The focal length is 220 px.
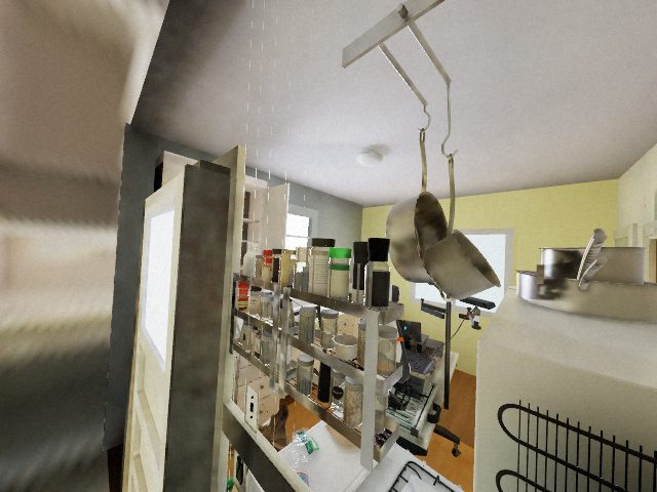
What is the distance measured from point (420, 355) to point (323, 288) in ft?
4.70

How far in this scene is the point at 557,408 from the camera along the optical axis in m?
0.28

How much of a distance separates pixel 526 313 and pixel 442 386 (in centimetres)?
134.4

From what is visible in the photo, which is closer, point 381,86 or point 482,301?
point 482,301

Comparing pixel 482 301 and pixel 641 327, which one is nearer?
pixel 641 327

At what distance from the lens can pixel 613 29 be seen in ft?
2.88

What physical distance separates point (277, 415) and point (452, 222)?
49.75 inches

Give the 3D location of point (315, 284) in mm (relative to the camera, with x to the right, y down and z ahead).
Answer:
(-32, 95, 533)

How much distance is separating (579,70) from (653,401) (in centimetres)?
161.0

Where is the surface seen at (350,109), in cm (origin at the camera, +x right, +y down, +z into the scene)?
(14.8, -91.9, 144.6)

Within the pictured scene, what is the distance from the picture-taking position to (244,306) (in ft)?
2.60

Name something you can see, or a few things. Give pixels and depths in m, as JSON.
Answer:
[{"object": "green plastic wrapper", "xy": [304, 440], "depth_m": 0.903}, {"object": "glass jar", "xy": [306, 377], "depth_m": 0.538}, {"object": "black-capped container", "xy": [372, 275], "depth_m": 0.411}, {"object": "hanging saucepan", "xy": [462, 260], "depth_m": 0.454}, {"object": "steel pots", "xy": [569, 295], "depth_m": 0.505}]

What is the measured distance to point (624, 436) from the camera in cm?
24.4

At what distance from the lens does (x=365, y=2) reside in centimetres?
82.4

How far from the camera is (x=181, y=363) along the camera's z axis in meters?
0.74

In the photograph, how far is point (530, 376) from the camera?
298mm

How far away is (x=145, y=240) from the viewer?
1286 mm

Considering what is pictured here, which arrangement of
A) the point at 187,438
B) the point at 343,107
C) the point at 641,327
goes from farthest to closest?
the point at 343,107 > the point at 187,438 > the point at 641,327
